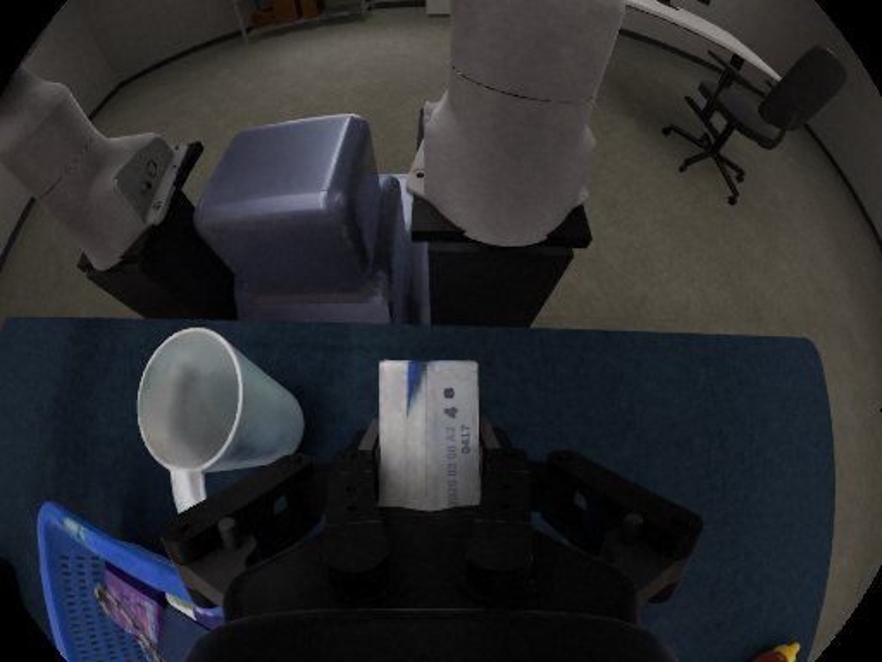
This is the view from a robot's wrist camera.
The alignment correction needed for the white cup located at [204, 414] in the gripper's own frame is 16.2 centimeters to the left and 1.4 centimeters down.
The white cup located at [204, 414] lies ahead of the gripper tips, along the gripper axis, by 5.4 centimeters.
